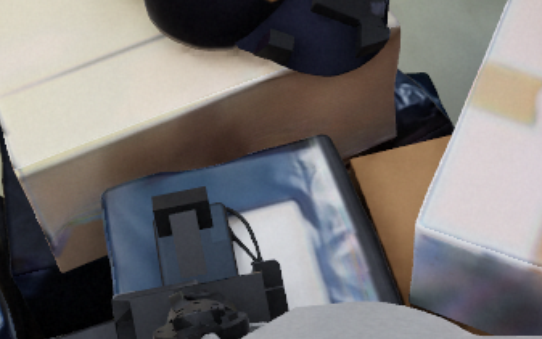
The camera sees the spot at pixel 452,240 at a depth of 79.1cm.
Of the spot at pixel 264,236 and the spot at pixel 76,270, the one with the larger depth is the spot at pixel 76,270.
The 3D distance between the spot at pixel 264,236 and the spot at pixel 84,42 comes to 28.1cm.
The spot at pixel 84,42 appears at a camera distance of 99.9cm.
